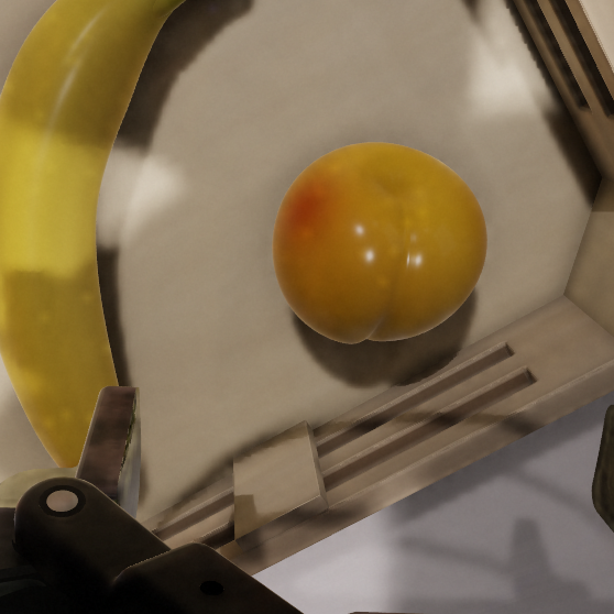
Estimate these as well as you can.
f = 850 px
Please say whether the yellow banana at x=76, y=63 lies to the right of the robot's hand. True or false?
false
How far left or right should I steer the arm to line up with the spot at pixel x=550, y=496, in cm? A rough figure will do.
right 10 cm
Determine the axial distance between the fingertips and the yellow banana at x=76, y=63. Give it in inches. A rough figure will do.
approx. 3 in
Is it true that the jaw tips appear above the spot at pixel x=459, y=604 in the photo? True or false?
true
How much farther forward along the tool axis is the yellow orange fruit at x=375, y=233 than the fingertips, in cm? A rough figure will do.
approx. 6 cm
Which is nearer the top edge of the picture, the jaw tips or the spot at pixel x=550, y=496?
the jaw tips
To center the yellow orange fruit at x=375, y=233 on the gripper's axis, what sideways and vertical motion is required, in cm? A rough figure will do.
right 1 cm and up 2 cm
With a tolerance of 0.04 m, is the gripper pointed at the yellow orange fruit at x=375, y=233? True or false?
true
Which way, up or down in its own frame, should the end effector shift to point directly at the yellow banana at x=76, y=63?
up
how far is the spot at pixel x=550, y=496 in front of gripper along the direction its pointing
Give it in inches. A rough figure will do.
approx. 5 in
